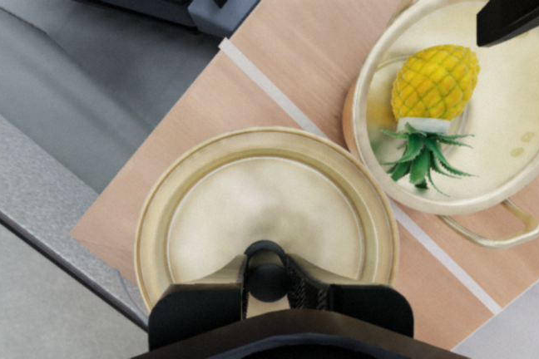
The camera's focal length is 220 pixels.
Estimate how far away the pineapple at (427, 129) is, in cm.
18.5
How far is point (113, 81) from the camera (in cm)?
92.2
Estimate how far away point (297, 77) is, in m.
0.225
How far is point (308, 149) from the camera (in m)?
0.133
